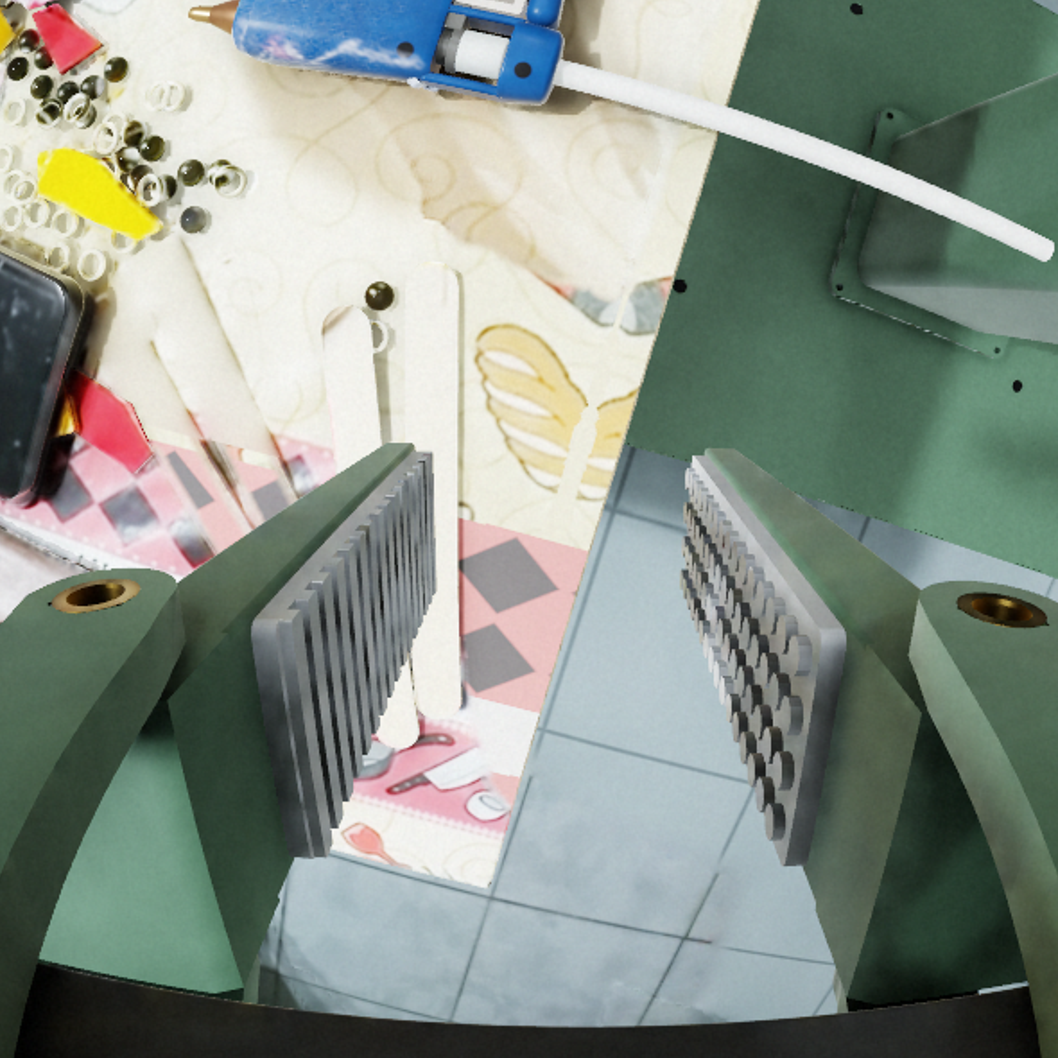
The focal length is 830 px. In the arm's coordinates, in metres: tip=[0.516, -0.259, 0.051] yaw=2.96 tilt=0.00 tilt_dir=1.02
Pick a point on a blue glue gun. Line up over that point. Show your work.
Blue glue gun: at (436, 0)
Going straight down, the gripper lands at: (564, 416)
Error right in the image ≈ -0.035 m
Error up in the image ≈ 0.112 m
Image right, in the arm's axes = (cos(yaw), sin(yaw)) = (cos(2.96), sin(2.96)) = (-0.984, 0.181)
Image up, in the arm's axes = (-sin(yaw), cos(yaw)) = (-0.181, -0.984)
Move = error right * image right + error up * image up = -0.035 * (-0.984, 0.181) + 0.112 * (-0.181, -0.984) = (0.014, -0.117) m
Goal = tip + move = (0.516, -0.259) + (0.014, -0.117) = (0.530, -0.376) m
Distance to move = sqrt(0.014^2 + (-0.117)^2) = 0.118 m
Lined up before the move (within 0.02 m)? 0.118 >= 0.02, so no
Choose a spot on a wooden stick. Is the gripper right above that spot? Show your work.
Wooden stick: at (345, 321)
Going straight down, the gripper lands at: (564, 416)
Error right in the image ≈ -0.060 m
Error up in the image ≈ 0.027 m
Image right, in the arm's axes = (cos(yaw), sin(yaw)) = (cos(2.96), sin(2.96)) = (-0.984, 0.181)
Image up, in the arm's axes = (-sin(yaw), cos(yaw)) = (-0.181, -0.984)
Move = error right * image right + error up * image up = -0.060 * (-0.984, 0.181) + 0.027 * (-0.181, -0.984) = (0.054, -0.037) m
Goal = tip + move = (0.516, -0.259) + (0.054, -0.037) = (0.570, -0.296) m
Distance to move = sqrt(0.054^2 + (-0.037)^2) = 0.065 m
Lined up (within 0.02 m)? 0.065 >= 0.02, so no
